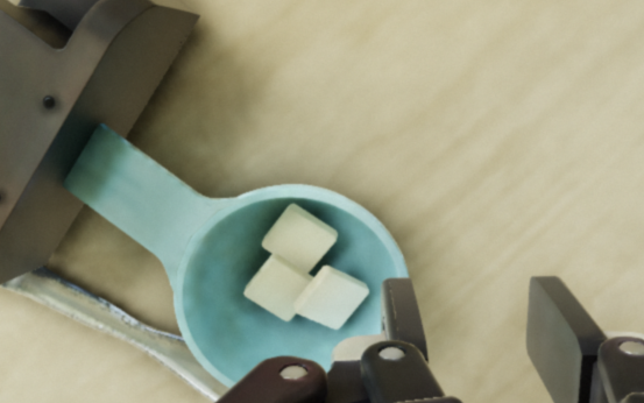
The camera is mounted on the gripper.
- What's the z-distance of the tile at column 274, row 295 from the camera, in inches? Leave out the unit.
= 8.7
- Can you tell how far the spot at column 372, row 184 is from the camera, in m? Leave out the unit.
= 0.220
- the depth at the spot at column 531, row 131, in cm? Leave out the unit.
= 21.2
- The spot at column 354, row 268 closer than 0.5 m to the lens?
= Yes
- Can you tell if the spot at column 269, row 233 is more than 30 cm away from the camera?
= No
